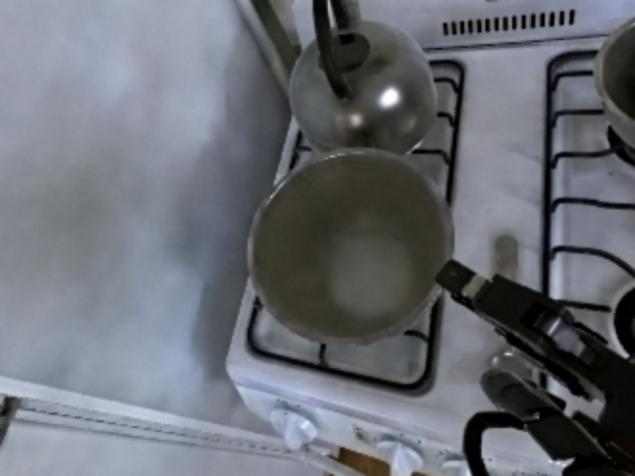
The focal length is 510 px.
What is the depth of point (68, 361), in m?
0.540
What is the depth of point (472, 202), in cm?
63.0
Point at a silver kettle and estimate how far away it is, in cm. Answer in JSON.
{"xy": [352, 106], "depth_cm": 60.7}
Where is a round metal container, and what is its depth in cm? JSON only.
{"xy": [373, 252], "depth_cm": 62.3}
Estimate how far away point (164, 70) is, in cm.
66.4
